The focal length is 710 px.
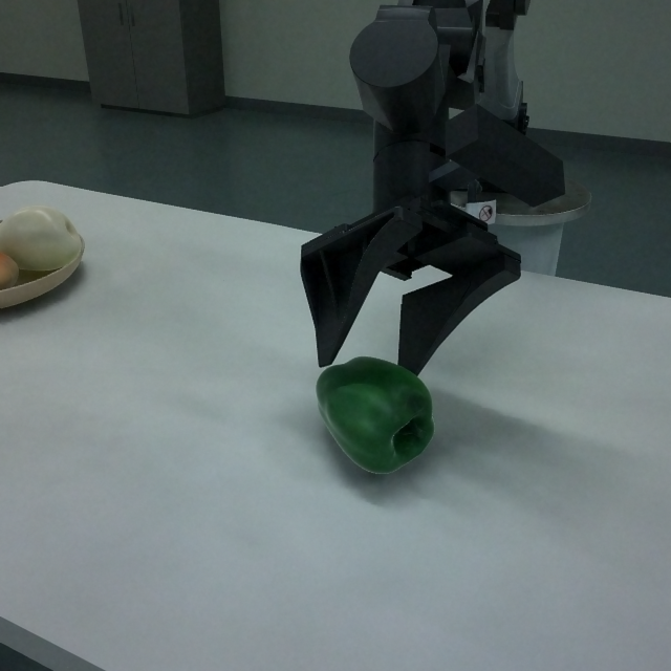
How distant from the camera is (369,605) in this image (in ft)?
1.277

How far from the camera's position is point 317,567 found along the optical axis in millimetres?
413

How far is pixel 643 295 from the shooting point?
744 mm

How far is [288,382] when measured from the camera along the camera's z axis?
23.22 inches

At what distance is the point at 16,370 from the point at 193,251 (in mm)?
293

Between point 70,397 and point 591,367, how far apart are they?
0.438 meters

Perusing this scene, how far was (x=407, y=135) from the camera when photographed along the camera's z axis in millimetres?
502

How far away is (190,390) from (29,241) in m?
0.275

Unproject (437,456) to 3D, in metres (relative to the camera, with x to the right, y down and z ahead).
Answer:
(0.073, 0.086, 0.504)

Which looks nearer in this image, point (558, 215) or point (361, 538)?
point (361, 538)

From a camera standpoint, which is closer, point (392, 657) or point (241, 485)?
point (392, 657)

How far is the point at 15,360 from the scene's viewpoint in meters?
0.619

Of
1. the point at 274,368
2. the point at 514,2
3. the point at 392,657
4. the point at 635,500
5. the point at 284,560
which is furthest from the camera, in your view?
the point at 514,2

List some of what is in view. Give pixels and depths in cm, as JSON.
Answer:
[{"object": "green bell pepper", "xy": [372, 405], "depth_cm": 45.7}]

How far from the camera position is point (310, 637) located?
0.371 meters

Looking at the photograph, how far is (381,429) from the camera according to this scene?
44.8 cm

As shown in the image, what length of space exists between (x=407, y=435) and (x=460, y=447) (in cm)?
5.5

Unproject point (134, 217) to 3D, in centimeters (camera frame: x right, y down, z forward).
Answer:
(-27.0, -15.8, 94.9)
